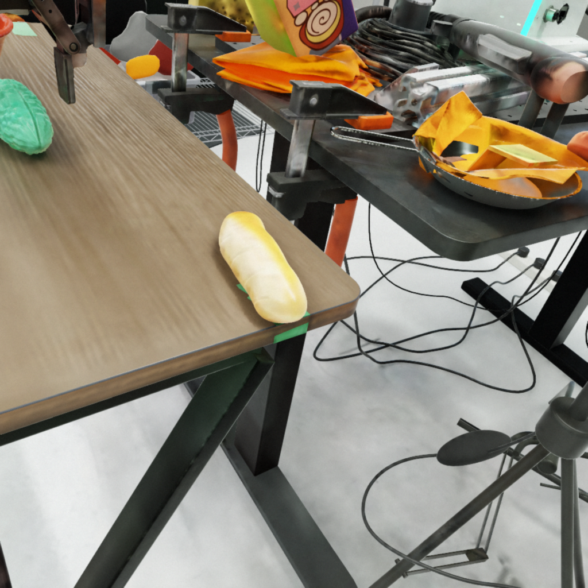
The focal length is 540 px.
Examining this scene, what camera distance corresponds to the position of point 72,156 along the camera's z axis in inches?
16.67

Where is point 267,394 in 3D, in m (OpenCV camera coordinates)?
(-0.041, 0.157, 0.839)

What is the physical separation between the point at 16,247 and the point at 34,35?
1.510 ft

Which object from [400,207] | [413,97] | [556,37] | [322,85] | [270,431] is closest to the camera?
[400,207]

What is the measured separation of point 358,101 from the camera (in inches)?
18.30

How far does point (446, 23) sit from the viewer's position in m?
0.588

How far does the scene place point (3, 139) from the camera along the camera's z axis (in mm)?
401

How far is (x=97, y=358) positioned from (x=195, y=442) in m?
0.106

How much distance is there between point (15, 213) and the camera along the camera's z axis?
1.146 ft

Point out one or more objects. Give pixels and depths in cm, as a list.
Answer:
- pan (483,188): 38.8 cm
- bar clamp (301,184): 47.6 cm
- yellow bread roll (262,281): 29.8 cm
- dark grey cylinder (570,74): 45.4 cm
- yellow block (515,154): 41.4 cm

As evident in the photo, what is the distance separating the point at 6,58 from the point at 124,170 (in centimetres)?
28.0

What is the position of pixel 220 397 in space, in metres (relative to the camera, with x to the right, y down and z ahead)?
(-0.046, 0.064, 0.333)

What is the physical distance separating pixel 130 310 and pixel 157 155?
19.9cm

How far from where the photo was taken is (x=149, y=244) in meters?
0.346

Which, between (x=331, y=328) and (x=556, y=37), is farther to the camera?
(x=331, y=328)

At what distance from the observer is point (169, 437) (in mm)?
359

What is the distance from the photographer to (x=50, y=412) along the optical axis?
24.6 cm

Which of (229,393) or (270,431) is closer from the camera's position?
(229,393)
